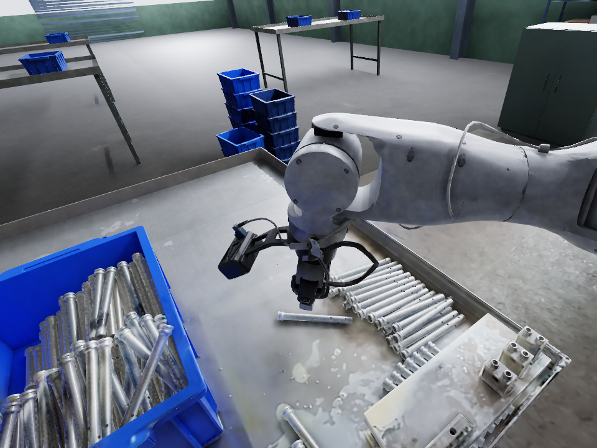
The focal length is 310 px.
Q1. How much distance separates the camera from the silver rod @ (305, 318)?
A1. Close to 521 millimeters.

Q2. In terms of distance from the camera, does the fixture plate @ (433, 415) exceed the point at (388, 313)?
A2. No

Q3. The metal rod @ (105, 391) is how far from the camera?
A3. 365 millimeters, roughly.

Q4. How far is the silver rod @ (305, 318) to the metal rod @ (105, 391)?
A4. My estimate is 272 millimeters.

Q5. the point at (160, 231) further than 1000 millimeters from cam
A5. No

